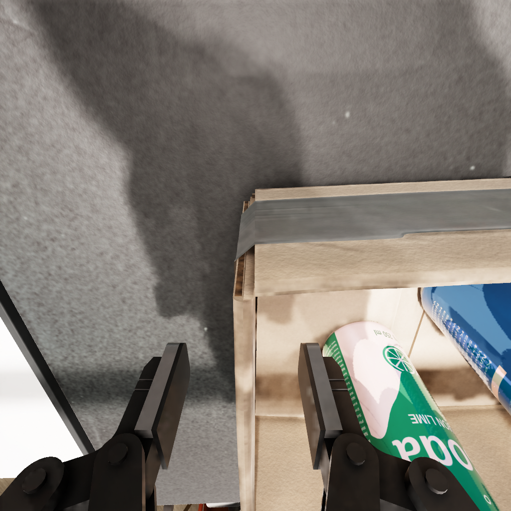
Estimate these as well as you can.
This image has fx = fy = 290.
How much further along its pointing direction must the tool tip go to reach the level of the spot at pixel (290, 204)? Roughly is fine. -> Roughly 4 cm ahead of the tips.
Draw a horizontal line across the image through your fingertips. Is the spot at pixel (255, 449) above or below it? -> In the image, the spot at pixel (255, 449) is below the fingertips.
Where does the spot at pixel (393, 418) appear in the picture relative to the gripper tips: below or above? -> In the picture, the spot at pixel (393, 418) is below the gripper tips.
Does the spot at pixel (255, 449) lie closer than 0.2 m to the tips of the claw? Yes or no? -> Yes.
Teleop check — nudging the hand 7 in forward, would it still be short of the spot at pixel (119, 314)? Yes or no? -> No.
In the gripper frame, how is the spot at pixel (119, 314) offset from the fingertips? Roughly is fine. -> Move the gripper 9 cm to the left, 4 cm down and 8 cm forward.
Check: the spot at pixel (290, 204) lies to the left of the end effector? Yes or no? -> No.
